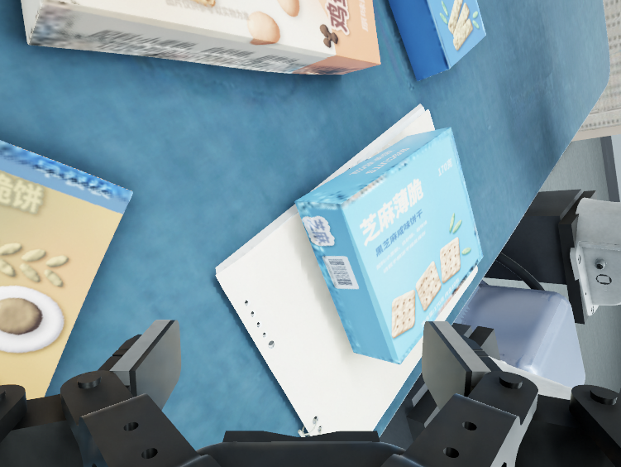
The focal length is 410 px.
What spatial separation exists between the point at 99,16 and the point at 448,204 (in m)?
0.290

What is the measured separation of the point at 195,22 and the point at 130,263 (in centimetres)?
13.5

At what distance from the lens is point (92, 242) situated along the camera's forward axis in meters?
0.203

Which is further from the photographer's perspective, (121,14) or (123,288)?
(123,288)

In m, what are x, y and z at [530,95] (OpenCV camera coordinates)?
(0.339, -0.212, 0.632)

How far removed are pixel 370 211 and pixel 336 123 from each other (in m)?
0.096

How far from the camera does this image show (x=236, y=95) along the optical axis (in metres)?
0.281

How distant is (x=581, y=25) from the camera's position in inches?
31.82

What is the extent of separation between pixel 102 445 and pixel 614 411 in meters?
0.102

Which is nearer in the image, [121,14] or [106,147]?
[121,14]

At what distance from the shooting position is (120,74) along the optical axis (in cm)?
23.0

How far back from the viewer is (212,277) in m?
0.269

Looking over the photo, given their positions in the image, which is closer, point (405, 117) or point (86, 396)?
point (86, 396)

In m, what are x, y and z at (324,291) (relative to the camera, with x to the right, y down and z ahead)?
(0.011, 0.046, 0.329)

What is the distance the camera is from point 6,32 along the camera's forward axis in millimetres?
195

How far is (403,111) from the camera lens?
16.17 inches

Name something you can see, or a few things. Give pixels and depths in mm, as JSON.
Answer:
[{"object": "light blue cookie box", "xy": [379, 244], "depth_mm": 299}]

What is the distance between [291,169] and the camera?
12.34 inches
